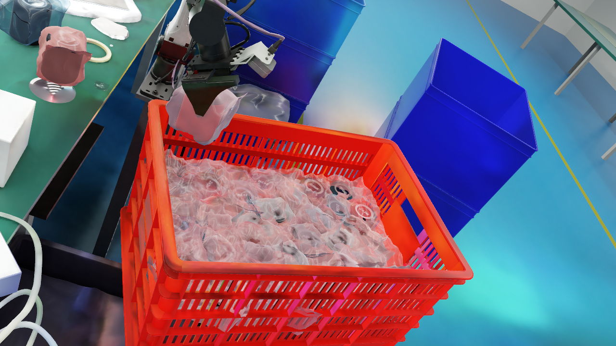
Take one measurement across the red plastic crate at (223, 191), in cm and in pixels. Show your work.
Actual size ≈ 81.0 cm
Opposite edges: (120, 222), (443, 222)
Apparent size = 443 − 120 = 323 px
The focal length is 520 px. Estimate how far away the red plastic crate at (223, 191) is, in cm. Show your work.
Distance from the camera = focal length × actual size / apparent size = 520 × 81.0 / 323 = 130.4 cm
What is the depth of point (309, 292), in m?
1.040
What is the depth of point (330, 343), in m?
1.211
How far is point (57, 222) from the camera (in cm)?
181.9
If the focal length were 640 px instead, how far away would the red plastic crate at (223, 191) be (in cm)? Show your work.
Distance from the camera = focal length × actual size / apparent size = 640 × 81.0 / 323 = 160.5 cm
